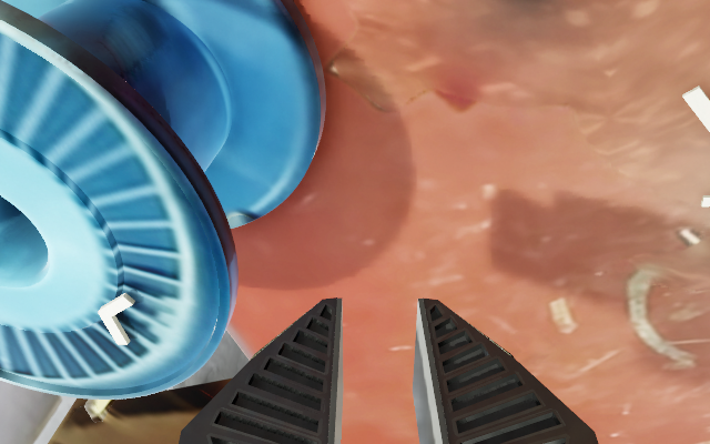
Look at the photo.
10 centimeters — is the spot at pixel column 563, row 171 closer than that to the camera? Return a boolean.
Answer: False
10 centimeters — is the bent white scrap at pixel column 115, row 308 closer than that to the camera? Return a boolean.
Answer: False
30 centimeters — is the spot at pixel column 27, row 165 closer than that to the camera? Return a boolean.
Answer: True
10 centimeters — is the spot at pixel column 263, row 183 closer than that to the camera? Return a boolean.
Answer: False
